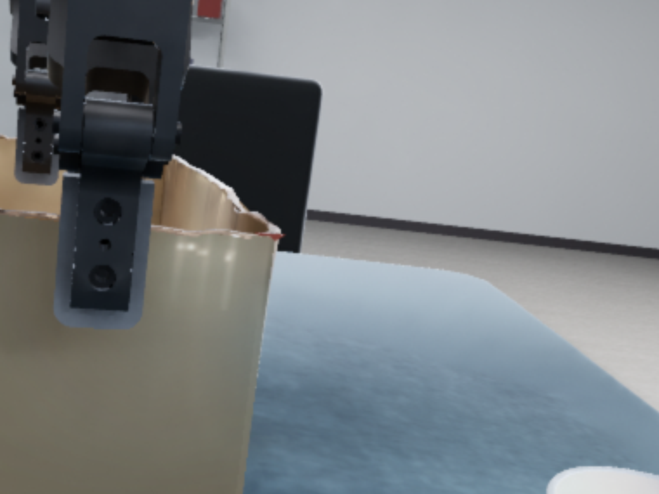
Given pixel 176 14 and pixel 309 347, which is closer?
pixel 176 14

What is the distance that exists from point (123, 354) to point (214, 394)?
32mm

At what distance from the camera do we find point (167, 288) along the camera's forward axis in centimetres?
23.6

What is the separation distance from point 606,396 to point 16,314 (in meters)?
0.544

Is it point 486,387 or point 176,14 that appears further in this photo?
point 486,387

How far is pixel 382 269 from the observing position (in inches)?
40.51

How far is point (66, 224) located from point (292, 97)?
1.533m

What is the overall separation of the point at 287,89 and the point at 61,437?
1497mm

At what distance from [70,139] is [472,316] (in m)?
0.730

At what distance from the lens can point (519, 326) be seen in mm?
847

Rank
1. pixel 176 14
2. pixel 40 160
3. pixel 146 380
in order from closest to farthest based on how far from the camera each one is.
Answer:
1. pixel 176 14
2. pixel 146 380
3. pixel 40 160

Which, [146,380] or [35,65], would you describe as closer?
[146,380]

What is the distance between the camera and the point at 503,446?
0.534m

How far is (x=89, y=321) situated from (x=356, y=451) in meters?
0.317

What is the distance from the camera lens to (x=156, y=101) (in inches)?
6.58

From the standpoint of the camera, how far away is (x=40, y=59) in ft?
1.287

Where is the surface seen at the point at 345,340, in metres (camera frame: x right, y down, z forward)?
(0.013, 0.080, 0.706)

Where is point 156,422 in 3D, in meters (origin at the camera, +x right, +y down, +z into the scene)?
(-0.053, 0.054, 0.247)

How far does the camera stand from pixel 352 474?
18.00 inches

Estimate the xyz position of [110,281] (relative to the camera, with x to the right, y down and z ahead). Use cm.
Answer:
(-5.3, 0.8, 19.1)

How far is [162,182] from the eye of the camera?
1.500 ft

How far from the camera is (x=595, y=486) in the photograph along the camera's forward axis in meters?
0.305

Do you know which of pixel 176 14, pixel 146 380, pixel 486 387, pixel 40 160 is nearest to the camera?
pixel 176 14
